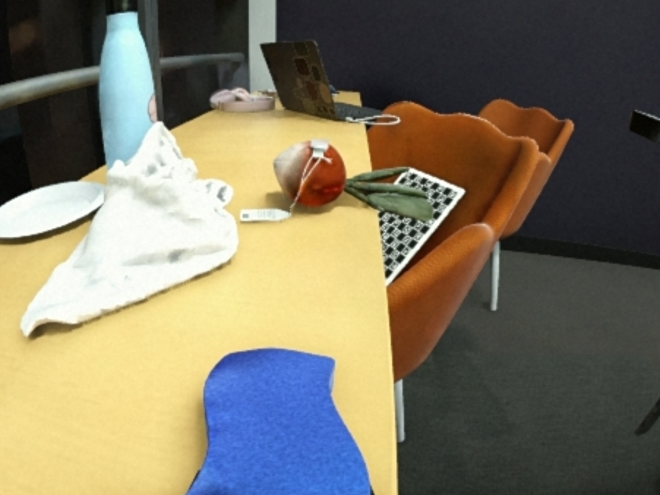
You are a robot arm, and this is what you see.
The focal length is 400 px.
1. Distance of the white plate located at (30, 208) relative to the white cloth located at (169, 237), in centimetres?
About 32.0 cm
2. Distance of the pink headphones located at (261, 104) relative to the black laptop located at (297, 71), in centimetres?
About 17.4 cm
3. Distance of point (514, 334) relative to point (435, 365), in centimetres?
About 41.0 cm
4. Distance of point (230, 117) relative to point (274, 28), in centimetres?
About 90.7 cm
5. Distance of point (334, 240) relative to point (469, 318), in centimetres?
About 129.9 cm
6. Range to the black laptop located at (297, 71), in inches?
About 37.8 in
